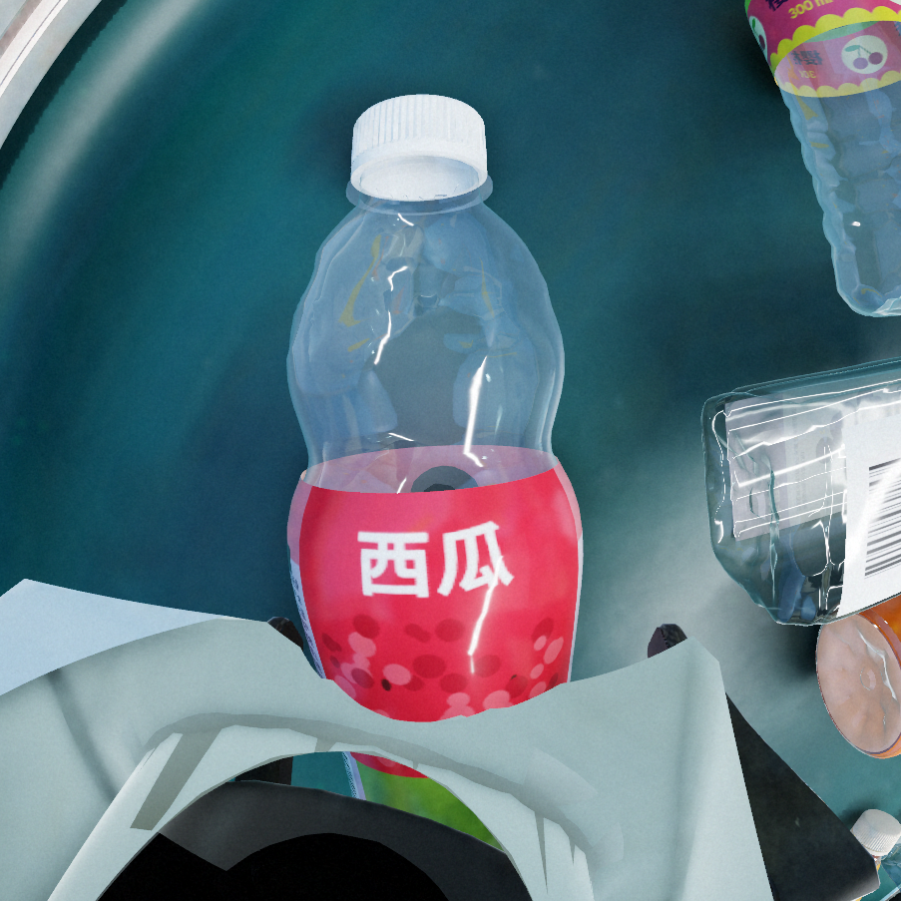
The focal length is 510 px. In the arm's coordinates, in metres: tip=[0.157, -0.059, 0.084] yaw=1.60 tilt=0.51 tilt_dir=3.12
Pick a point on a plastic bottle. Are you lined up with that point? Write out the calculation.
Plastic bottle: pixel (420, 299)
Spot straight below the gripper: (473, 579)
Gap right in the image: about -0.007 m
Gap up in the image: about 0.075 m
Image right, in the arm's axes = (cos(yaw), sin(yaw)) = (cos(1.60), sin(1.60)) = (-0.029, 1.000)
Image up, in the arm's axes = (-sin(yaw), cos(yaw)) = (-1.000, -0.029)
Move = gap right * image right + gap up * image up = -0.007 * (-0.029, 1.000) + 0.075 * (-1.000, -0.029) = (-0.075, -0.009) m
New position = tip + move = (0.157, -0.059) + (-0.075, -0.009) = (0.082, -0.068) m
Distance to move = sqrt((-0.075)^2 + (-0.009)^2) = 0.076 m
Lined up (within 0.02 m)? 0.076 >= 0.02, so no
